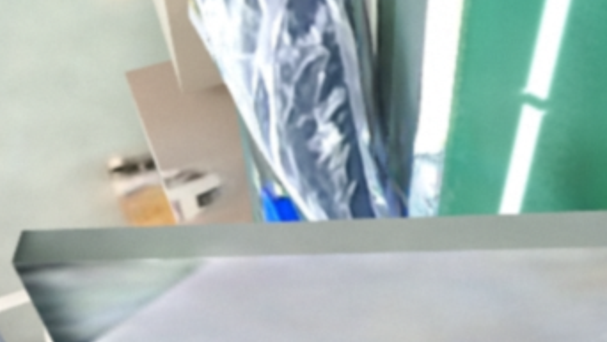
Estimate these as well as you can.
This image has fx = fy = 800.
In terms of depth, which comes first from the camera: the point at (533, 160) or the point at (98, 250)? point at (98, 250)
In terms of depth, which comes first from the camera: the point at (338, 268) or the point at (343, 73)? point at (338, 268)
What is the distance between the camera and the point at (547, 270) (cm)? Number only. 10.1
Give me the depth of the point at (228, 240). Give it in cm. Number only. 10.1
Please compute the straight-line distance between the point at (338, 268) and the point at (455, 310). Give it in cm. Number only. 1.9
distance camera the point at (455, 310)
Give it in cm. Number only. 10.8
